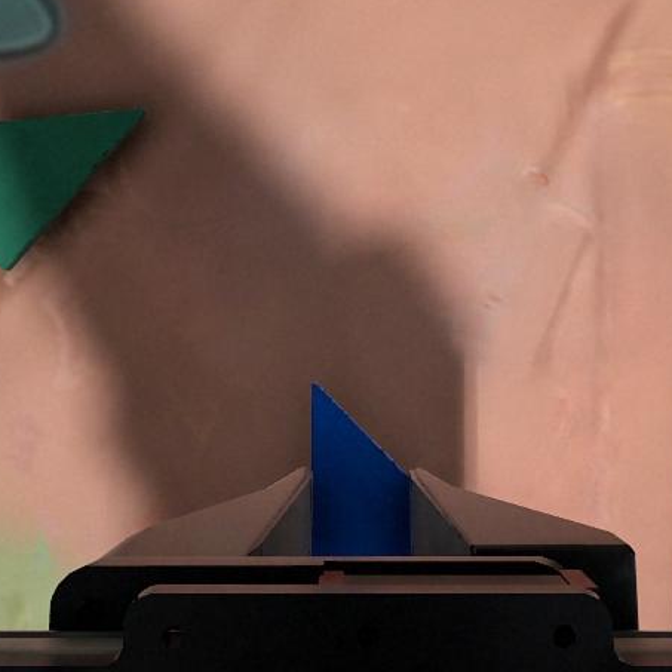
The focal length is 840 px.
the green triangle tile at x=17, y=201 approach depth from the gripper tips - 4.1 centimetres
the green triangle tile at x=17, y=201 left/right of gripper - left
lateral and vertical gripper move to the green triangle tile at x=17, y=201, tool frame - left 9.5 centimetres, up 8.0 centimetres
